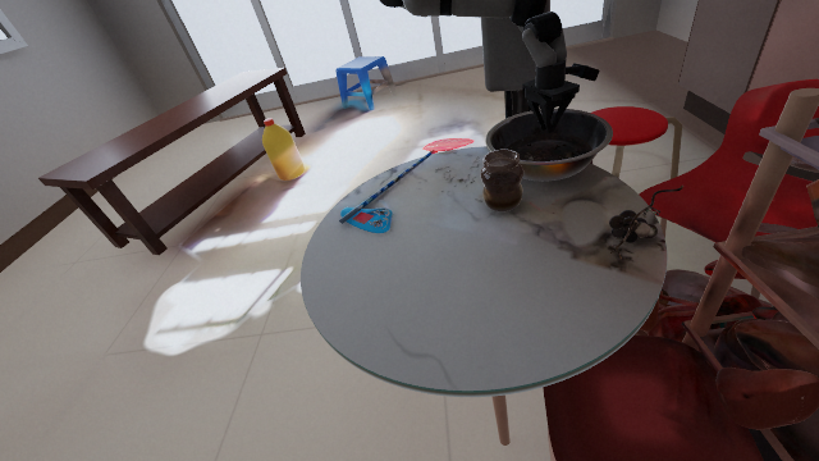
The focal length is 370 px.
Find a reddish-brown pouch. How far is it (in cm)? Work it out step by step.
Position in the image: (739, 388)
Endpoints: (766, 428), (767, 370)
Apparent span = √((767 − 766)² + (428 − 370)²) = 58 px
Actual span ≈ 8.2 cm
Distance from the camera = focal length × actual span / apparent span = 370 × 8.2 / 58 = 52.3 cm
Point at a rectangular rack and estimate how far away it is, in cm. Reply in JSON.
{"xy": [800, 314], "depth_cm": 46.0}
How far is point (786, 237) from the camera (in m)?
0.539
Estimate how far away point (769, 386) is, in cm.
48.1
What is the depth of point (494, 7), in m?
0.722
